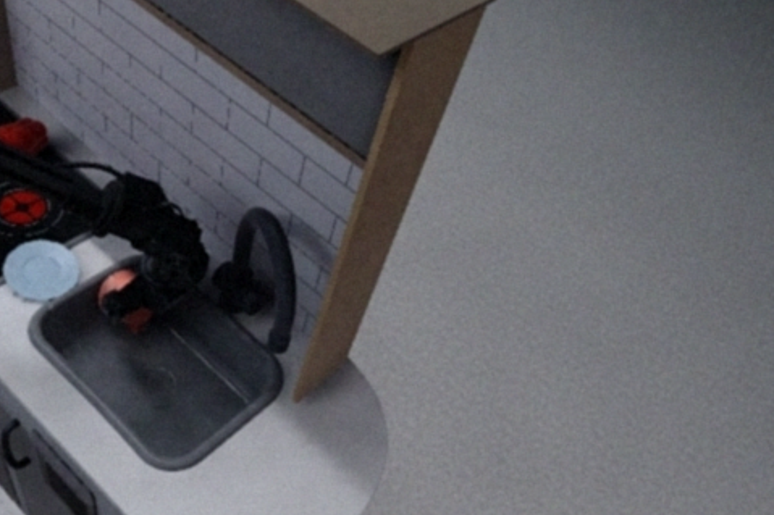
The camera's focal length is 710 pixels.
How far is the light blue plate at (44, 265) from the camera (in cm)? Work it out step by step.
True size ~ 7.9 cm
Opposite edges: (3, 270), (80, 270)
Size in the image = 80 - 3 = 77 px
Distance = focal length * true size / size in the image = 710 * 7.9 / 77 = 72.8 cm
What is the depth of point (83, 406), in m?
0.693
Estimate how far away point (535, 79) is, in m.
2.292
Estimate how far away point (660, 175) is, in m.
2.090
